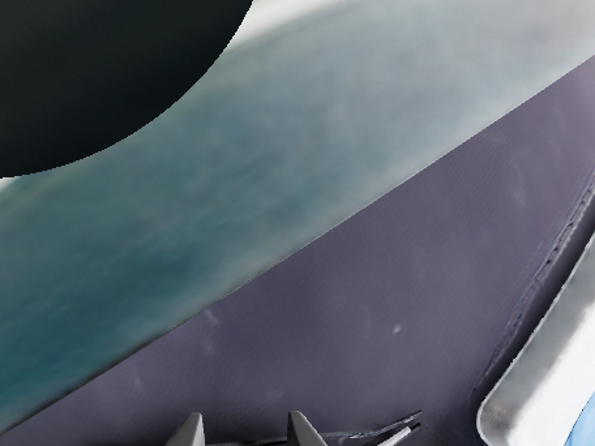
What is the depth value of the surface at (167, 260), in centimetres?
2.2 cm

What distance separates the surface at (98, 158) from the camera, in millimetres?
16 mm

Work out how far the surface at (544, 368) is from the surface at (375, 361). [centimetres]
5.1 cm

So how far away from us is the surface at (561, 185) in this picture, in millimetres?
133 mm

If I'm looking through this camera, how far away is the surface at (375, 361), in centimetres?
11.3 cm

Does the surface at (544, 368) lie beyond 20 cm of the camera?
No

